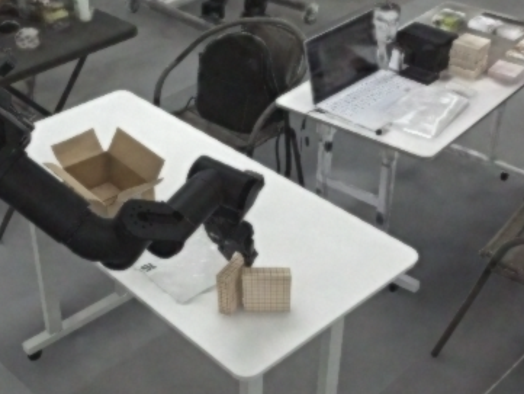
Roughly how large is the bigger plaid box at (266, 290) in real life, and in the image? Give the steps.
Real span ≈ 10.3 cm
Endpoints: (242, 290), (290, 290)
Span in the image = 290 − 242 = 48 px
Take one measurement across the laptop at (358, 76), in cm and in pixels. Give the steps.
Real span ≈ 33.6 cm
Endpoints: (324, 32), (384, 111)
Span in the image = √((384 − 324)² + (111 − 32)²) = 99 px
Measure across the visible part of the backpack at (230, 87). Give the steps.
Real span ≈ 37.6 cm
Endpoints: (210, 121), (260, 39)
Span in the image = √((260 − 210)² + (121 − 39)²) = 96 px
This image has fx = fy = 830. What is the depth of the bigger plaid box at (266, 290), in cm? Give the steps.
Depth = focal length × real span ÷ span in the image = 830 × 10.3 ÷ 48 = 178.1 cm
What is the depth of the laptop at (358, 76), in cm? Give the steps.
Depth = focal length × real span ÷ span in the image = 830 × 33.6 ÷ 99 = 281.7 cm
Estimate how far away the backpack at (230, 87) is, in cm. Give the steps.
Depth = focal length × real span ÷ span in the image = 830 × 37.6 ÷ 96 = 325.1 cm
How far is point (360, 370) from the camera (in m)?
2.746
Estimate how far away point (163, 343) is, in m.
2.867
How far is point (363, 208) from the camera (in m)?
3.509
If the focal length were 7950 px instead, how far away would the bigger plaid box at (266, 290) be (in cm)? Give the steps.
Depth = focal length × real span ÷ span in the image = 7950 × 10.3 ÷ 48 = 1705.9 cm
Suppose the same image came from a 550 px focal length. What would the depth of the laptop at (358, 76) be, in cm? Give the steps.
Depth = focal length × real span ÷ span in the image = 550 × 33.6 ÷ 99 = 186.7 cm
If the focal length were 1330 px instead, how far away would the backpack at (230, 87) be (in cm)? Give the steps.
Depth = focal length × real span ÷ span in the image = 1330 × 37.6 ÷ 96 = 520.9 cm
